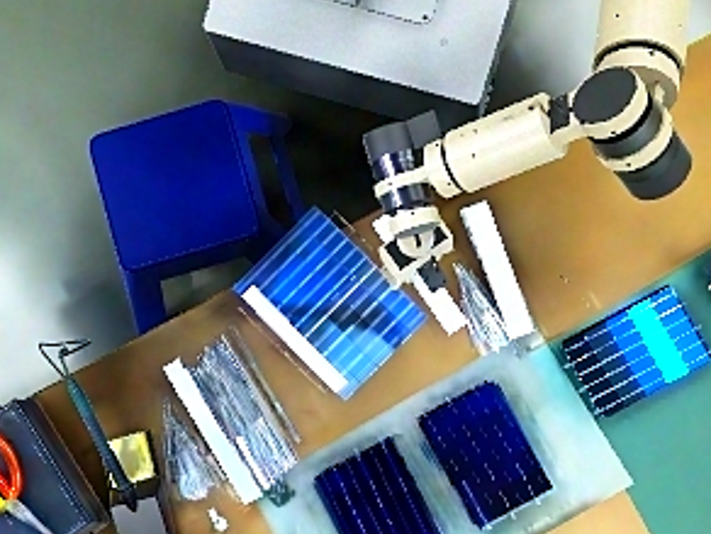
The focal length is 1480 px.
<question>How far back from the lens is the blue solar panel near (332, 291)? Answer in a sentence.</question>
<answer>It's about 2.01 m away.</answer>
<question>At what distance from the camera does the soldering station near (49, 493) appear? Tell me briefly.</question>
<answer>1.89 m from the camera.</answer>
<question>Determine the additional camera distance of the point at (617, 425) over the point at (668, 59). Answer in a sentence.</question>
<answer>Depth difference is 0.37 m.</answer>
<question>From the camera, how far is the white strip near (493, 252)? Tell me briefly.</question>
<answer>1.98 m from the camera.</answer>
